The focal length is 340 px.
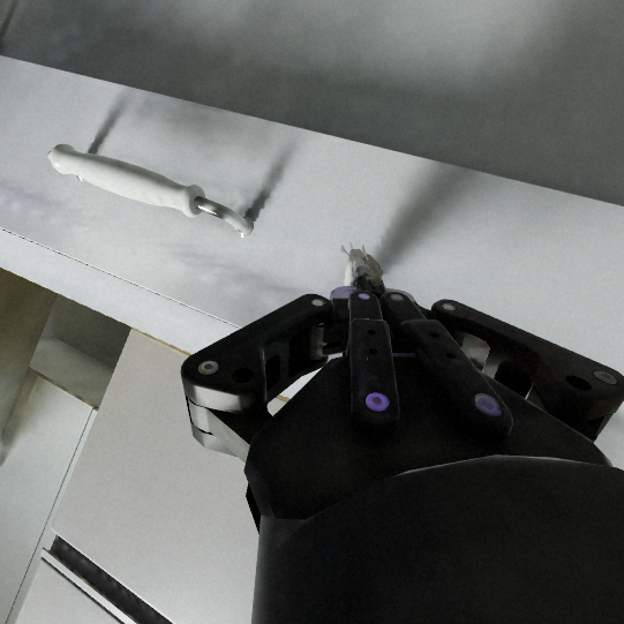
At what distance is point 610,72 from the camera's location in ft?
0.659

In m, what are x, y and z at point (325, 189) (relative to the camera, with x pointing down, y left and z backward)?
(-0.072, -0.008, -0.192)

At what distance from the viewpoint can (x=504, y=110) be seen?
212 mm

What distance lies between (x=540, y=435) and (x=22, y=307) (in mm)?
1035

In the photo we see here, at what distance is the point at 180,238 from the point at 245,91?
135mm

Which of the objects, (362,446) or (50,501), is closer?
(362,446)

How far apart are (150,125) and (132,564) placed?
45.4 centimetres

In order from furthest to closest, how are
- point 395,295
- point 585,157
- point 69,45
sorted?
point 69,45 > point 585,157 > point 395,295

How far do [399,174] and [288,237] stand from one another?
71 mm

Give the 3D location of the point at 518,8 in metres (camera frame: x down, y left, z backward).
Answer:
(-0.203, -0.138, -0.215)

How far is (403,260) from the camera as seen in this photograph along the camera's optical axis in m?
0.180

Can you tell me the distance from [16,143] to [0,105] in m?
0.039

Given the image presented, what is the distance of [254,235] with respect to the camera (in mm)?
200

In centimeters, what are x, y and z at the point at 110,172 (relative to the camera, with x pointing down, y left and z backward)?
(-7.7, 11.1, -18.2)

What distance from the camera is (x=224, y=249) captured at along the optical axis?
0.203 m

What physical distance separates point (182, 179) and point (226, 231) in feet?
0.159

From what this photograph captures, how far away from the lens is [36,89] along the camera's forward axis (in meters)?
0.246

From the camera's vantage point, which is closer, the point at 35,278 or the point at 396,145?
the point at 396,145

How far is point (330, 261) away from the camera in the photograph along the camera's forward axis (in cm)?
18.9

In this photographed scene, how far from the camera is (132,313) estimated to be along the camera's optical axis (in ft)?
0.763

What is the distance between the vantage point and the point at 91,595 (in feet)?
1.322

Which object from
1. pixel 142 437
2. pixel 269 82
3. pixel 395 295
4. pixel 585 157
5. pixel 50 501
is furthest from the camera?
pixel 50 501

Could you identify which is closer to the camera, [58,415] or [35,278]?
[35,278]
